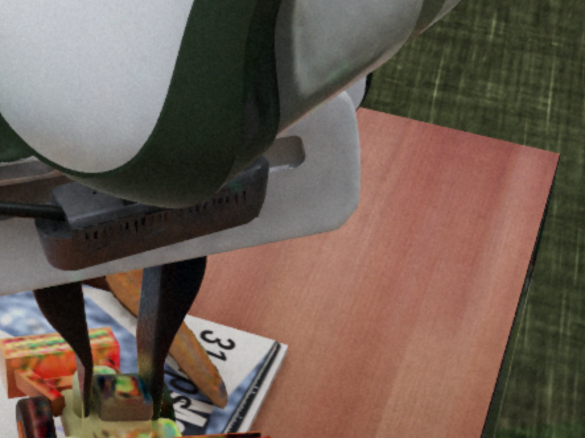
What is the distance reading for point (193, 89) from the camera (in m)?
0.392

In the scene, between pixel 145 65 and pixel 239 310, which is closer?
pixel 145 65

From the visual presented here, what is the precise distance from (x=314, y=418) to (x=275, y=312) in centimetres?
9.1

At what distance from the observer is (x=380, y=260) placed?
996 mm

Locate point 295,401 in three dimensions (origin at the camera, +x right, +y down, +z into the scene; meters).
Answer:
(0.001, 0.104, 0.890)

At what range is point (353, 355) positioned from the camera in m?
0.924

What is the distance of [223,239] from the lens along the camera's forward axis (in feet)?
2.081

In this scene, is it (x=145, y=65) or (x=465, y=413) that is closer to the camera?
(x=145, y=65)

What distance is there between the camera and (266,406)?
2.903 ft

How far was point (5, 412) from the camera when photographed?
840 mm

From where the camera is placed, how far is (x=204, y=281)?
0.965m

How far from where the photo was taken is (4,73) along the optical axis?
1.352 feet

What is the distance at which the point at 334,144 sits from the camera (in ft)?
2.061

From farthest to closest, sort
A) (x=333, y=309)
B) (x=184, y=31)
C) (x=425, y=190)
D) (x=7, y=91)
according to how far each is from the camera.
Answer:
(x=425, y=190)
(x=333, y=309)
(x=7, y=91)
(x=184, y=31)

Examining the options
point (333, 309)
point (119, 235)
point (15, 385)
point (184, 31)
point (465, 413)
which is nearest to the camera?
point (184, 31)

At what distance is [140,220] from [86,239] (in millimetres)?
20

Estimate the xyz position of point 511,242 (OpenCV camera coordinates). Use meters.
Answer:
(0.143, 0.015, 1.022)

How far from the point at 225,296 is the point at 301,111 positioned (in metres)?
0.527

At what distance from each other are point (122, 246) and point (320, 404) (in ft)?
1.164

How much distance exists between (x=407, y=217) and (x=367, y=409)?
0.184 meters

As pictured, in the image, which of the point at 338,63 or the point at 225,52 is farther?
the point at 338,63

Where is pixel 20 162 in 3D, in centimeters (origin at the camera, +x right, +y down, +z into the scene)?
(-9.6, -2.0, 55.0)
